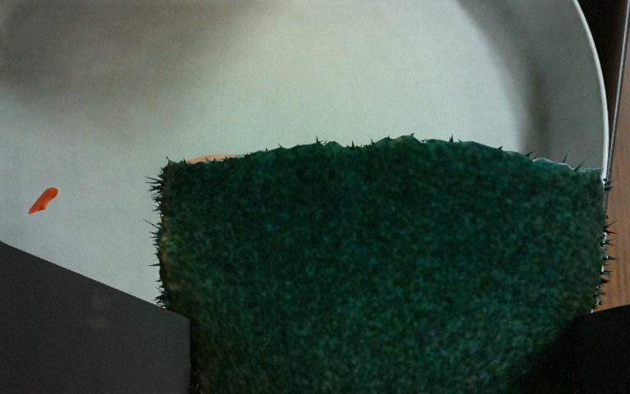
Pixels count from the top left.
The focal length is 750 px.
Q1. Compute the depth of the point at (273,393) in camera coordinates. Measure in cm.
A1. 8.6

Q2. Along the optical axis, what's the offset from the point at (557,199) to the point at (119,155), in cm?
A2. 12.0

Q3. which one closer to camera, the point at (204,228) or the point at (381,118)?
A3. point at (204,228)

